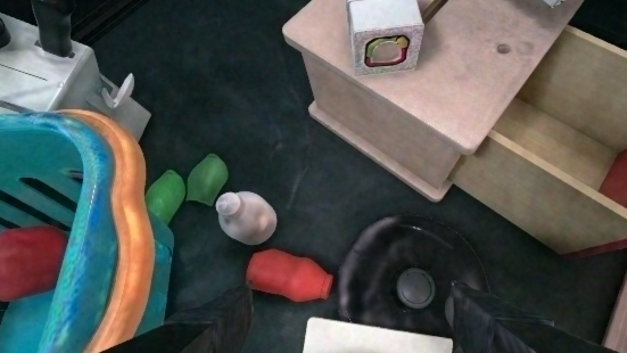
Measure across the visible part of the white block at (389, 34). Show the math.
Real size ≈ 3.8 cm
Edges: (350, 39), (423, 30)
Size in pixels = sqrt((423 - 350)^2 + (39 - 30)^2) = 74 px
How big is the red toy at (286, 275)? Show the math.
Real size ≈ 6.1 cm
Edges: (249, 264), (330, 288)
Size in pixels = sqrt((330 - 249)^2 + (288 - 264)^2) = 84 px
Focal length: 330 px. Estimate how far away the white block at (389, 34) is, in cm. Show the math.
Depth = focal length * real size / size in pixels = 330 * 3.8 / 74 = 16.9 cm
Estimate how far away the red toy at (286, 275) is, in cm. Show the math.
Depth = focal length * real size / size in pixels = 330 * 6.1 / 84 = 24.0 cm
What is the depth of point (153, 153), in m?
0.309
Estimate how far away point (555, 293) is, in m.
0.245
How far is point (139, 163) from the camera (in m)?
0.173
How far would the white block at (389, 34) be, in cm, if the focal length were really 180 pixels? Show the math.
Depth = focal length * real size / size in pixels = 180 * 3.8 / 74 = 9.2 cm
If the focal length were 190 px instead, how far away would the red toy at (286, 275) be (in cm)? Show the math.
Depth = focal length * real size / size in pixels = 190 * 6.1 / 84 = 13.8 cm
